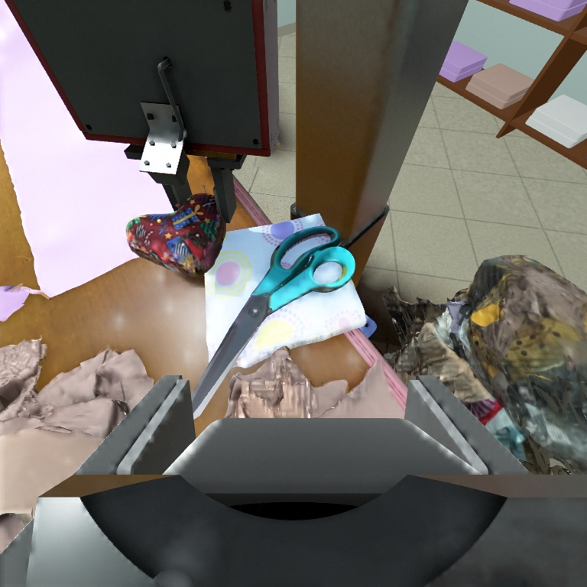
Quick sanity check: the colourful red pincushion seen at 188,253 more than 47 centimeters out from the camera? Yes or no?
no
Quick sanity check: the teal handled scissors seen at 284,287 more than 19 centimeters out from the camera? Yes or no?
yes
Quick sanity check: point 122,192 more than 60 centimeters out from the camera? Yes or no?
no
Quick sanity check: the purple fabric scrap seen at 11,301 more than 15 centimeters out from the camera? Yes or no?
yes
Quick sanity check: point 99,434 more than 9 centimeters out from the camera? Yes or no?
yes
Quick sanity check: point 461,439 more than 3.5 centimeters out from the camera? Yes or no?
yes
